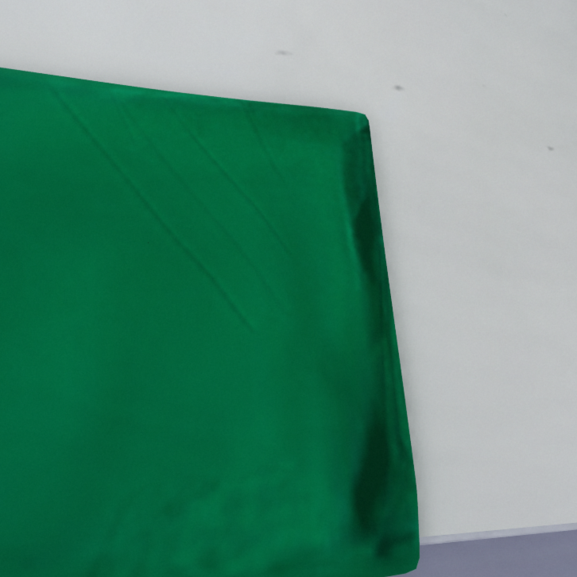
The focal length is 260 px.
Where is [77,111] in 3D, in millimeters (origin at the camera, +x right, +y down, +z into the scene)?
(-84, -70, 102)

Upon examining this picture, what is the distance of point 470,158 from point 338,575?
0.613ft

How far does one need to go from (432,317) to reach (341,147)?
0.086 m

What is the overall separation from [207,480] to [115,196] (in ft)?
0.353

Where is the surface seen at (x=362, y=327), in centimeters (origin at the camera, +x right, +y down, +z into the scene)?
(3.0, 1.5, 10.3)

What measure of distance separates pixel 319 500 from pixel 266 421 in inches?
1.28

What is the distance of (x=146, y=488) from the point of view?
8.5 centimetres

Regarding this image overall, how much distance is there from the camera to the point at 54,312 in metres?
0.089

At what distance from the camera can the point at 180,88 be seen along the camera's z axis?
118 mm

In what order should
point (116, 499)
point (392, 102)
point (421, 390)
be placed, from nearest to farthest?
1. point (116, 499)
2. point (421, 390)
3. point (392, 102)

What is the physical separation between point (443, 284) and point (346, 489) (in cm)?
9.4

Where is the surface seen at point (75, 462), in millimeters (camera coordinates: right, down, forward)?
(-69, 56, 83)

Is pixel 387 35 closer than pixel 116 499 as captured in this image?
No

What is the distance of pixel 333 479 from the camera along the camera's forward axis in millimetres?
93

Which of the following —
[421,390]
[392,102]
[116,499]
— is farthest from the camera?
[392,102]

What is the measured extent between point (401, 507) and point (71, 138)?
0.186 m

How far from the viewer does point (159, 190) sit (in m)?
0.101

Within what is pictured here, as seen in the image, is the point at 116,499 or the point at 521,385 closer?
the point at 116,499

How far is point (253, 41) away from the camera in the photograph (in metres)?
0.127

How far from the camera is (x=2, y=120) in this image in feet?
0.320

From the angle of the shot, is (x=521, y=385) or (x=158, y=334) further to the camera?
(x=521, y=385)

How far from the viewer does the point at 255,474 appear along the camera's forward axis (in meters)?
0.090

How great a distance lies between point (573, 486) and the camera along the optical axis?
0.112 meters
